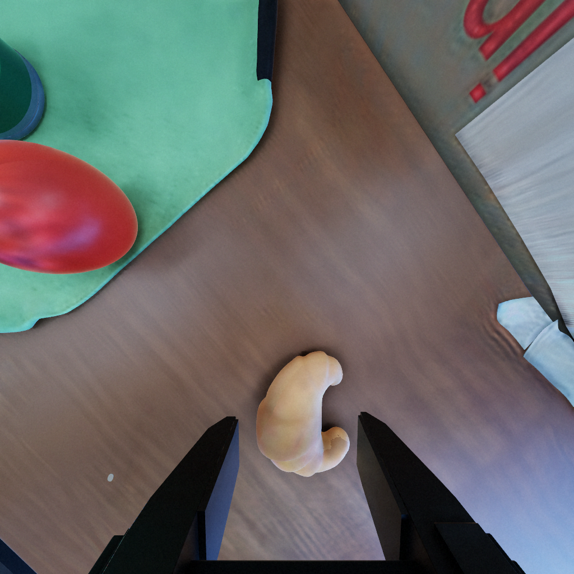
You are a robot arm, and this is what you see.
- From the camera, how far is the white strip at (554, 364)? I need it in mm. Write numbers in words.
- one hundred two millimetres
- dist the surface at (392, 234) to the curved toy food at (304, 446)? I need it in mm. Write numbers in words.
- one hundred fifteen millimetres
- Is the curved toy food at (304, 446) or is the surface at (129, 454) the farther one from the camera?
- the surface at (129, 454)
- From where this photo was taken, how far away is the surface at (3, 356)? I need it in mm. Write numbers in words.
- ninety-six millimetres
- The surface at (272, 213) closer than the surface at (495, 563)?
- no
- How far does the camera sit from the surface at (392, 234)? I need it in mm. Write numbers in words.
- ninety-seven millimetres
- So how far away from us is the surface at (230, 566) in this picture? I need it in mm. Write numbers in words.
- forty millimetres
